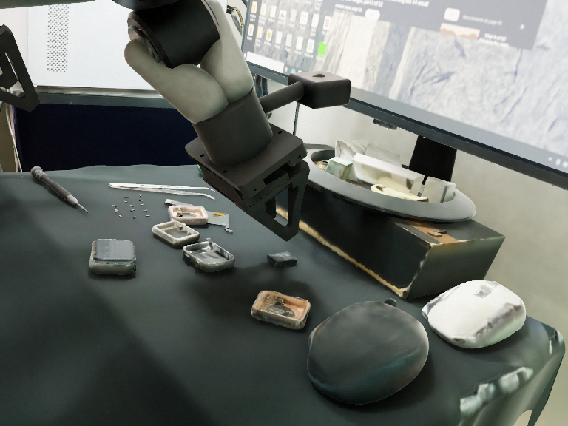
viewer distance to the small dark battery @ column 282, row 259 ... 56 cm.
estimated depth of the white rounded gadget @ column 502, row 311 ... 48 cm.
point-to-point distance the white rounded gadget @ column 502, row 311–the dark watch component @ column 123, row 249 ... 32 cm.
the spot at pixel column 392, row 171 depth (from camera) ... 63 cm.
